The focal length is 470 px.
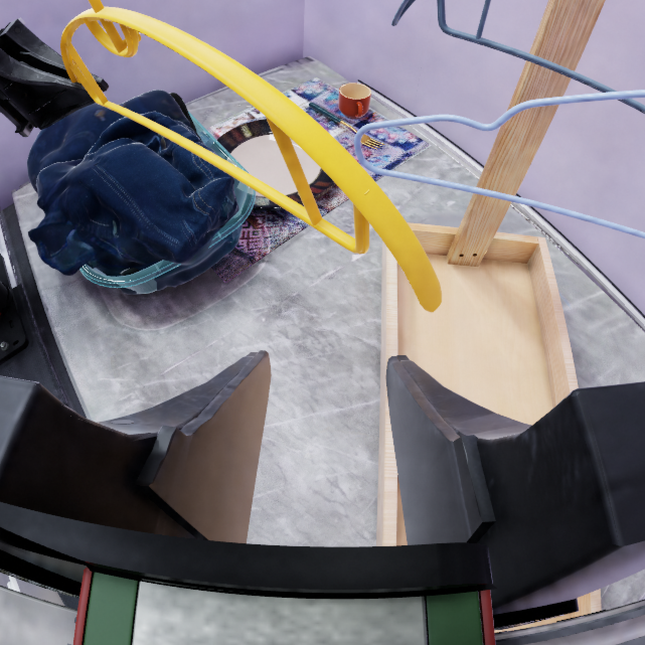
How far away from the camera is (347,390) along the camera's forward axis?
557 mm

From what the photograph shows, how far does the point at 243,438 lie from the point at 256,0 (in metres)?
0.951

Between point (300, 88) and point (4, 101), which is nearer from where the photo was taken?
point (4, 101)

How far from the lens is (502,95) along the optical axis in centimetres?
63.4

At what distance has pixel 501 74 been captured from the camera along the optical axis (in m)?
0.612

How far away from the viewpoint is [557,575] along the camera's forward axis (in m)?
0.037

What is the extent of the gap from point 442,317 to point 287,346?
206 millimetres

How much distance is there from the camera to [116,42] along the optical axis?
0.658 ft

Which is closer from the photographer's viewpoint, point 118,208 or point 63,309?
point 118,208

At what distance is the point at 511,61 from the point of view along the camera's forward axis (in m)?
0.581

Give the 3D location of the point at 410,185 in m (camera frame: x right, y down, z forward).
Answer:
(0.143, -0.224, 0.736)

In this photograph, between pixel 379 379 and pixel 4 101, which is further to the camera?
pixel 379 379

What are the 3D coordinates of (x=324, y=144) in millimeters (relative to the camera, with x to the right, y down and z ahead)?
(0, -58, 144)

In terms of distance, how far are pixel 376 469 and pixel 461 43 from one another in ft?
2.121

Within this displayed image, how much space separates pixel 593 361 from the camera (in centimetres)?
57.7

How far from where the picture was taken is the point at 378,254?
2.171ft

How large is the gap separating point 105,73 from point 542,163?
775mm
